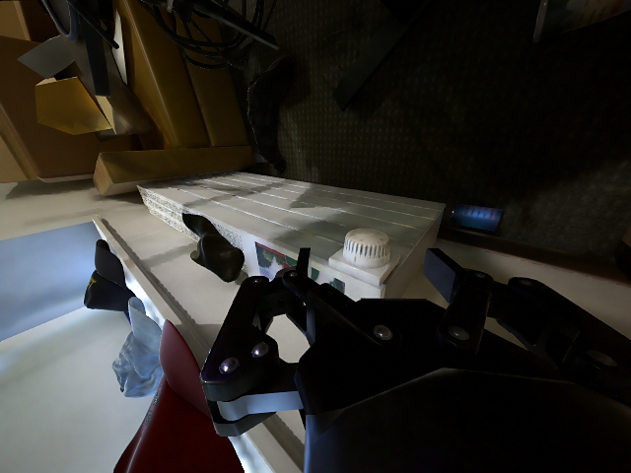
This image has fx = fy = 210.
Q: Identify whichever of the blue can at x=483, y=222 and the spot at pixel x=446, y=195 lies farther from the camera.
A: spot at pixel x=446, y=195
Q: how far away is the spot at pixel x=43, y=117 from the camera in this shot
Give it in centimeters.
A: 73.1
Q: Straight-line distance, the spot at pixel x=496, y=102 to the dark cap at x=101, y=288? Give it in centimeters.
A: 122.0
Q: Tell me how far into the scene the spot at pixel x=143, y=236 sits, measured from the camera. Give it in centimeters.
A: 69.5
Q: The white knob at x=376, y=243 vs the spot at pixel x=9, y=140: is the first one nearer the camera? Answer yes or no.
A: yes
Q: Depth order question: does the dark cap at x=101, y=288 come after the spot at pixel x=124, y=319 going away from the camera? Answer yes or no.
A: no
